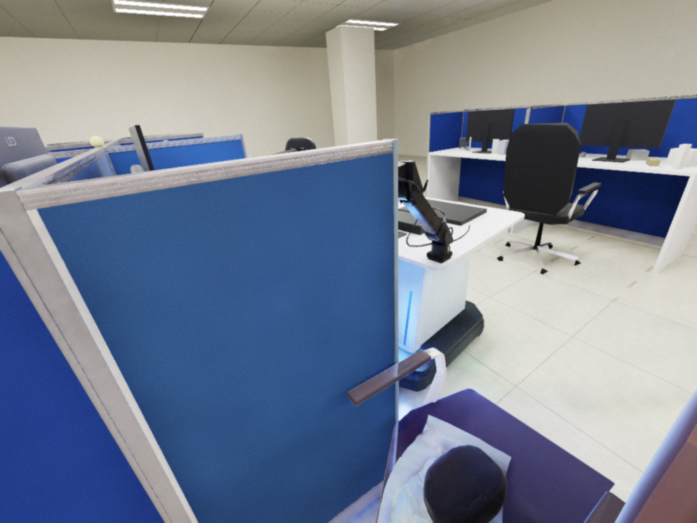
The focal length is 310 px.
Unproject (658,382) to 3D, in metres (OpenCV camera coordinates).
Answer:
(1.487, 0.579, 1.486)

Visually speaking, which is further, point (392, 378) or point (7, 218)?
point (392, 378)

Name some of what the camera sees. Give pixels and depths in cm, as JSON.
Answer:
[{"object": "black computer monitor", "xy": [141, 141], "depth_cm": 62.6}]

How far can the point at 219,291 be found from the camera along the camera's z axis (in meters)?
0.552

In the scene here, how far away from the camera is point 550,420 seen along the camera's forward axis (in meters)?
1.350

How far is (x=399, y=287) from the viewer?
1.469 m

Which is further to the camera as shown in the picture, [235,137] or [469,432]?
[235,137]

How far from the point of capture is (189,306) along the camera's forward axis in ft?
1.745

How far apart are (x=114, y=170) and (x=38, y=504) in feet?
4.240

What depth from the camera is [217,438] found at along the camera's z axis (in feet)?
2.150

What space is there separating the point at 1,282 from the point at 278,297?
1.247 ft

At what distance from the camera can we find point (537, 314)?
2015 mm

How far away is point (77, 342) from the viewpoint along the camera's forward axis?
0.462 meters

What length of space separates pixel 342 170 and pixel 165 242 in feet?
1.095

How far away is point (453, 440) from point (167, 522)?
68.0 cm

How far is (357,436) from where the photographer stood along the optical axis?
926mm

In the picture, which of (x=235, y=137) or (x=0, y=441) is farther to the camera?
(x=235, y=137)

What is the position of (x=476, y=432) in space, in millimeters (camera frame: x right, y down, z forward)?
(351, 469, 848)
